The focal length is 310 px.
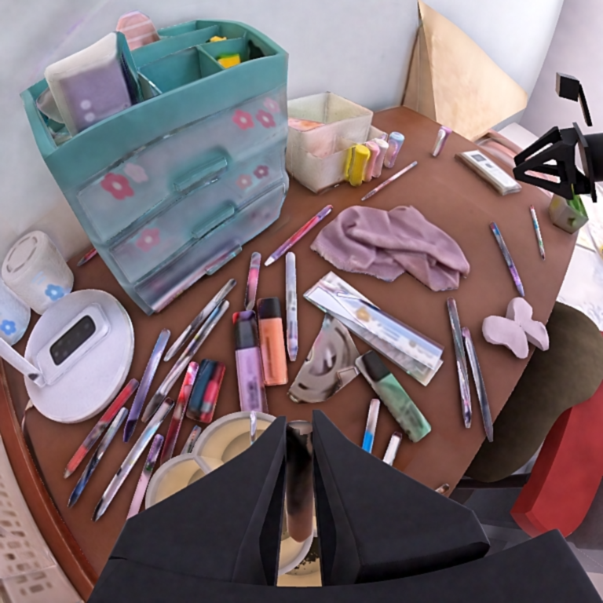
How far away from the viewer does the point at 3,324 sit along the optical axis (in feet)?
0.871

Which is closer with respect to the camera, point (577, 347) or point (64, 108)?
point (64, 108)

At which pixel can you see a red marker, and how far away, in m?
(190,381), 0.284 m

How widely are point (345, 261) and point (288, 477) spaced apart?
0.289 meters

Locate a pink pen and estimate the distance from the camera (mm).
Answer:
(137, 498), 218 mm

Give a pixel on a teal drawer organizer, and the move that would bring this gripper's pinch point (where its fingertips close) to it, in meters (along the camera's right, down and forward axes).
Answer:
(129, 182), offset (-0.139, -0.143, 0.102)

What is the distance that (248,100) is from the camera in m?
0.236

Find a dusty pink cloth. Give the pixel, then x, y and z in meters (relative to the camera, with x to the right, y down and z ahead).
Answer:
(407, 250), at (0.136, -0.066, 0.374)

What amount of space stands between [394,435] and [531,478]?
0.249 meters

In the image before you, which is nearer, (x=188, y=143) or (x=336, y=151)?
(x=188, y=143)

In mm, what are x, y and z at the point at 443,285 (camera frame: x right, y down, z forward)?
(177, -20, 354)

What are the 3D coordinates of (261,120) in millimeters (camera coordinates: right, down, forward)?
(-39, -180, 265)

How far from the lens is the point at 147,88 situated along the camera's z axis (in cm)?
18.4

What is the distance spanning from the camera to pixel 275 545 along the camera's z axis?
0.227 ft

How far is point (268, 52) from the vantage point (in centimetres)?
22.5

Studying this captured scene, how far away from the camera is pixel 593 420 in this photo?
10.93 inches

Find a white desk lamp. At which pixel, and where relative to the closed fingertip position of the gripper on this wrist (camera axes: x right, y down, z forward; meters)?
[80, 366], offset (-0.242, 0.025, 0.162)

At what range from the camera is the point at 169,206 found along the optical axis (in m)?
0.256

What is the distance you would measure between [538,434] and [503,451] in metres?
0.057

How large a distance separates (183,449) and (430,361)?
26.5 centimetres

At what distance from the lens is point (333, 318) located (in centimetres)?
33.1

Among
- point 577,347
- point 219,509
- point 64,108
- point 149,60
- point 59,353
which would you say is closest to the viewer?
point 219,509
